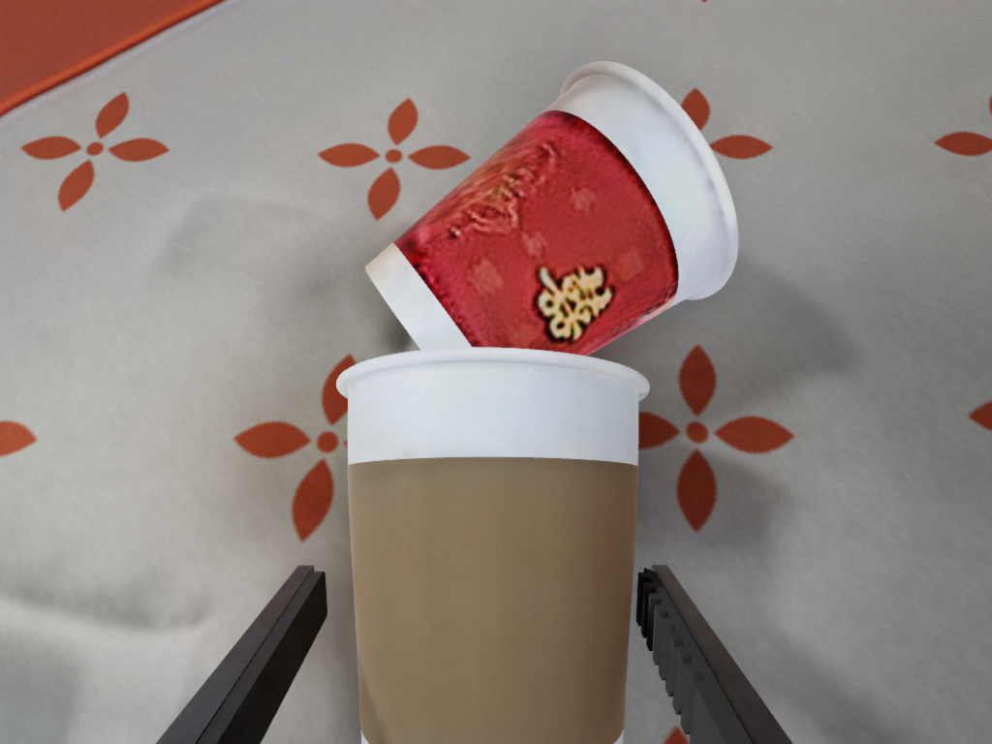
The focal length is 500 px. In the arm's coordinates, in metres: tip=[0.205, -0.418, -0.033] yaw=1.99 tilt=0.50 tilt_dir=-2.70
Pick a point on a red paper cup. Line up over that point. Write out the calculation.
Red paper cup: at (646, 181)
Spot straight below the gripper: (486, 583)
Gap right in the image: about 0.038 m
Gap up in the image: about 0.087 m
Image right, in the arm's axes = (cos(yaw), sin(yaw)) = (cos(1.99), sin(1.99)) = (-0.407, 0.913)
Image up, in the arm's axes = (-sin(yaw), cos(yaw)) = (-0.913, -0.407)
Move = gap right * image right + gap up * image up = 0.038 * (-0.407, 0.913) + 0.087 * (-0.913, -0.407) = (-0.095, -0.001) m
New position = tip + move = (0.205, -0.418) + (-0.095, -0.001) = (0.110, -0.419) m
Length of the move = sqrt((-0.095)^2 + (-0.001)^2) = 0.095 m
Lined up before moving (within 0.02 m)? 0.095 >= 0.02, so no
